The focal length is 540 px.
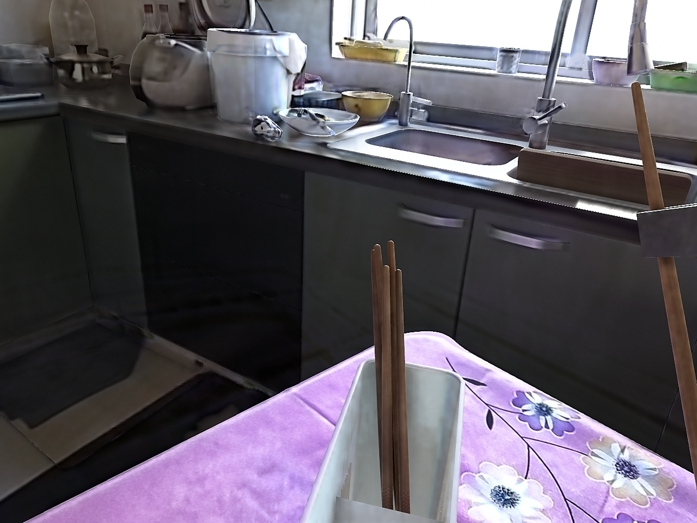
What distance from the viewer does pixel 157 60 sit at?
1518 mm

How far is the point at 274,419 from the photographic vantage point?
531 millimetres

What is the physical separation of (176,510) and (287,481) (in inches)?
3.60

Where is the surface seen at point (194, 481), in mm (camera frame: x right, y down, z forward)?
(-131, 187, 458)

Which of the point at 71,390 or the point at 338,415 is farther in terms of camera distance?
the point at 71,390

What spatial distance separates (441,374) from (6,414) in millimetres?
1656

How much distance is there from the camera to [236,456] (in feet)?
1.590

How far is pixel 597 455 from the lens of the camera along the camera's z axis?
0.510 m

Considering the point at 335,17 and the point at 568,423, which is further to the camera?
the point at 335,17

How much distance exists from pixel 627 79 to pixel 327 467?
1.417 meters

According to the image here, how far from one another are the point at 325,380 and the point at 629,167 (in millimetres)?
694

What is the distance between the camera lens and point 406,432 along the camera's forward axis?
349 millimetres

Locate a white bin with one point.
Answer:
[263,89]

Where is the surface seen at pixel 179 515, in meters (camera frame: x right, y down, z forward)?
(-0.134, 0.201, 0.426)

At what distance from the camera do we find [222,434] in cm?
50.9

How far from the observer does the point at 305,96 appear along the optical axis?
154.8cm

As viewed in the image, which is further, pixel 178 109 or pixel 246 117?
pixel 178 109

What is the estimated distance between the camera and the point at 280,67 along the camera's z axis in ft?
4.727

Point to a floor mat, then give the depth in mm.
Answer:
(62, 408), 1603 mm
